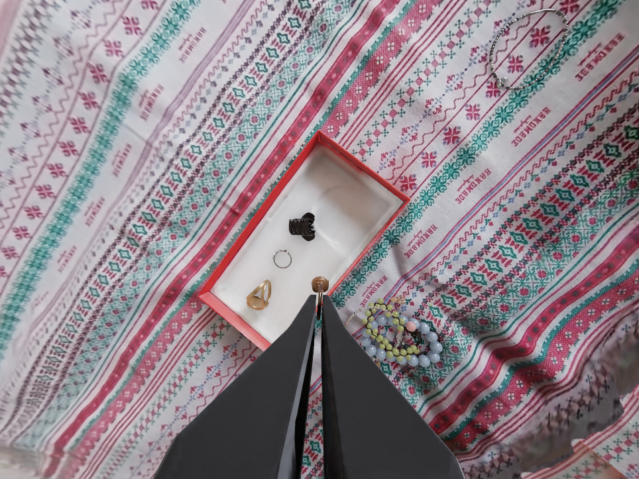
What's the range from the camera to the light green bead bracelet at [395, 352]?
8.7 in
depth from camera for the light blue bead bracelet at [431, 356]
8.4 in
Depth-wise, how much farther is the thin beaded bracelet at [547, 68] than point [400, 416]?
6.0 in
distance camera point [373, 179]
7.0 in
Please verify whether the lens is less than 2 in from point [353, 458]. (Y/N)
Y
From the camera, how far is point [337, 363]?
2.1 in
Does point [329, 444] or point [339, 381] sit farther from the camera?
Point [329, 444]
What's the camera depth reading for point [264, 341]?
7.6 in
